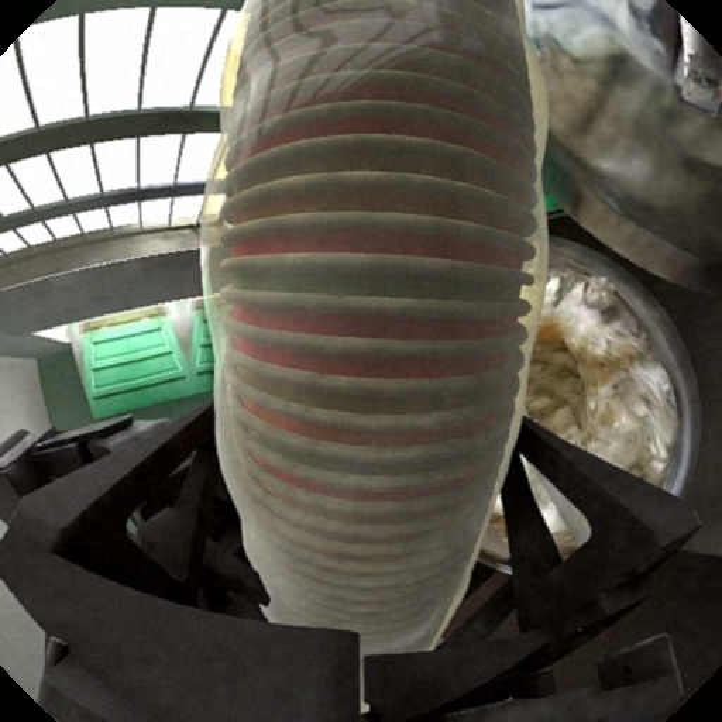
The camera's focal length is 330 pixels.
Pick the nearer of the large round metal container at [684, 470] and pixel [577, 105].
Pixel [577, 105]
Which is the more distant of pixel [653, 222] and pixel [629, 319]?
Pixel [629, 319]
Depth estimate for pixel [612, 357], please. Give it in millimetres.
Roughly 214 mm
please estimate depth for pixel [629, 568]
Give it in millimetres.
Roughly 40 mm
So how far away from us is pixel [686, 482] in this picture? Give it in millimetres.
Roughly 159 mm
Can you measure the large round metal container at [684, 470] to pixel [612, 357]? Give it in millimetres.
Roughly 120 mm
Need depth of pixel [580, 466] from the camera. Give it in millimetres.
Roughly 63 mm
